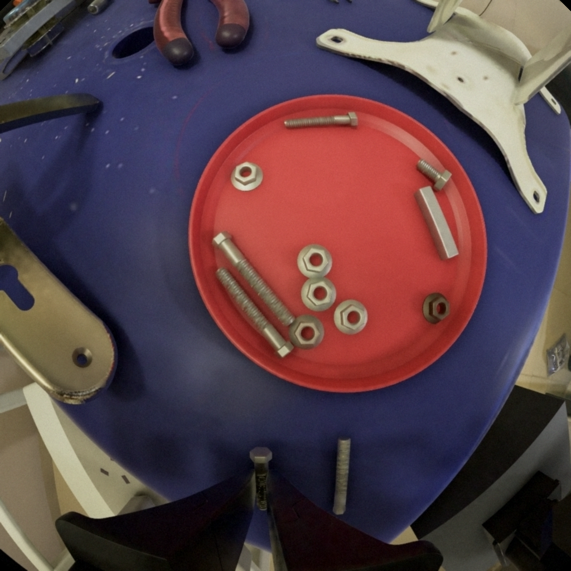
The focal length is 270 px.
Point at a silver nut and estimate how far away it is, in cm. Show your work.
Location: (311, 301)
Edge pixels: (301, 293), (336, 293)
Span in pixels = 336 - 301 = 35 px
True span ≈ 1.4 cm
Depth = focal length * true span / span in pixels = 270 * 1.4 / 35 = 10.8 cm
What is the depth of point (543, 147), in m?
0.12
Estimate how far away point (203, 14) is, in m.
0.12
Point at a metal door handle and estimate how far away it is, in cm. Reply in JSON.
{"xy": [42, 343], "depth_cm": 7.6}
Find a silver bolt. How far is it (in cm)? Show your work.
Location: (246, 306)
Edge pixels: (215, 271), (287, 354)
Span in pixels = sqrt((287 - 215)^2 + (354 - 271)^2) = 110 px
True span ≈ 4.2 cm
Depth = focal length * true span / span in pixels = 270 * 4.2 / 110 = 10.3 cm
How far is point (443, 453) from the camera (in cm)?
10.5
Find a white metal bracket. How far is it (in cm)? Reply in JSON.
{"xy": [492, 65], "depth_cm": 10.2}
